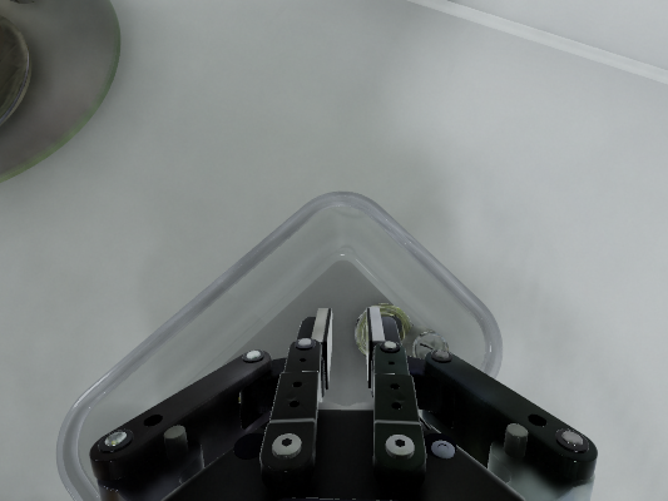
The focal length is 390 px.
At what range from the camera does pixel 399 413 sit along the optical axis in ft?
0.333

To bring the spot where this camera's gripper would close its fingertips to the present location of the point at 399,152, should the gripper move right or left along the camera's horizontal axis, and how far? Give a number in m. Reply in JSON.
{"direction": "right", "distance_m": 0.036}

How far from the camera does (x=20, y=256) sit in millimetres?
244

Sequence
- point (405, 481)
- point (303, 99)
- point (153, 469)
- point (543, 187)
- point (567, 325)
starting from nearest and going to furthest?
point (405, 481), point (153, 469), point (567, 325), point (543, 187), point (303, 99)

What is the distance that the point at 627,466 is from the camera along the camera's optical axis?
0.193m

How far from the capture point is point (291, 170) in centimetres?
25.4

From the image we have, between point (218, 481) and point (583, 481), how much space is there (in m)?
0.088

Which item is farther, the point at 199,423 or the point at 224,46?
the point at 224,46

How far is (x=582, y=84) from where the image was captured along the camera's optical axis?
265mm

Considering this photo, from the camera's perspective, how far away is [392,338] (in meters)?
0.161

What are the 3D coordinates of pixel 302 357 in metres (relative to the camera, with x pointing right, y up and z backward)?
(-0.011, -0.038, -0.137)

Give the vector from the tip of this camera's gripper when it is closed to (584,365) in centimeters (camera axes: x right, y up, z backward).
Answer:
(13.3, -2.8, -1.9)

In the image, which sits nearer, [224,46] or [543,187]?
[543,187]

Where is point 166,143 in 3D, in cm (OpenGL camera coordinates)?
(-11.1, 7.1, -26.4)

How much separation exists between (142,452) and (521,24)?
336mm

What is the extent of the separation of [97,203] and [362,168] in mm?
169

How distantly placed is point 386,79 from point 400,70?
13 mm

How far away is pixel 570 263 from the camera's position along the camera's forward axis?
22.7cm

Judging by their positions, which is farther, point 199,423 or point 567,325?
point 567,325

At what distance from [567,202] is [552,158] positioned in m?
0.032

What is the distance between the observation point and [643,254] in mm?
227

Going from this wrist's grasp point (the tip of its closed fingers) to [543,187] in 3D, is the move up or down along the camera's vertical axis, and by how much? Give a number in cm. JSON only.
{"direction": "up", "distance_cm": 7.7}

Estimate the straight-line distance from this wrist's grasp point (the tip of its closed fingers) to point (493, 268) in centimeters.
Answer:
10.0

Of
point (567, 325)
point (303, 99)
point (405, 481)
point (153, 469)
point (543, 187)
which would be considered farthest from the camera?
point (303, 99)

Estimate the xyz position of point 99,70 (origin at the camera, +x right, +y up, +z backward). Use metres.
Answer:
(-0.161, 0.125, -0.278)

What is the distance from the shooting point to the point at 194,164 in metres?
0.258

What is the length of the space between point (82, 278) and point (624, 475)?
1.044ft
